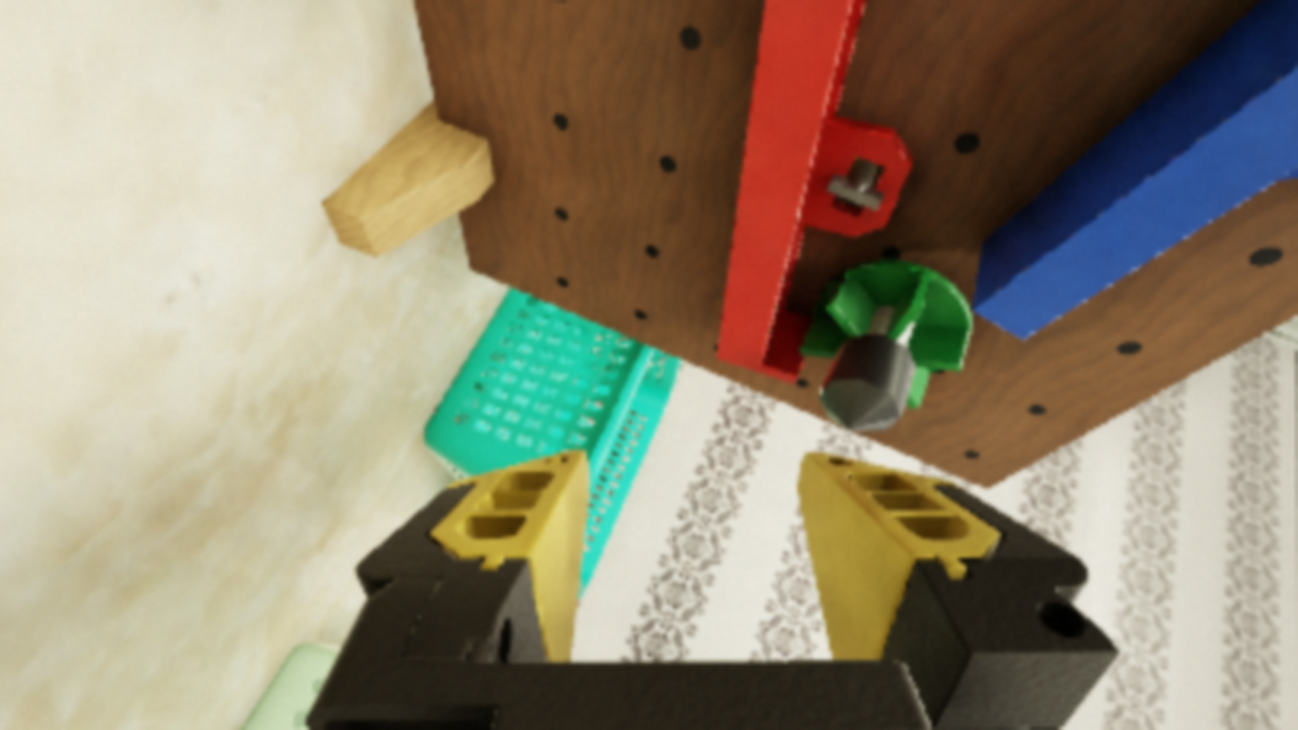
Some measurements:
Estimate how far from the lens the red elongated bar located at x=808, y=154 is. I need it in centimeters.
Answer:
Estimated at 13.6 cm.
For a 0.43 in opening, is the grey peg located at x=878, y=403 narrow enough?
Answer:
no
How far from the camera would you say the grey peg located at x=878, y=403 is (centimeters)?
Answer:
The camera is 17.0 cm from the grey peg located at x=878, y=403.
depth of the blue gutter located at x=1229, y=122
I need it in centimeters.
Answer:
10.2 cm.
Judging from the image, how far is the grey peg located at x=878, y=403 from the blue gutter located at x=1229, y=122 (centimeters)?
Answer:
Close to 9.2 cm.
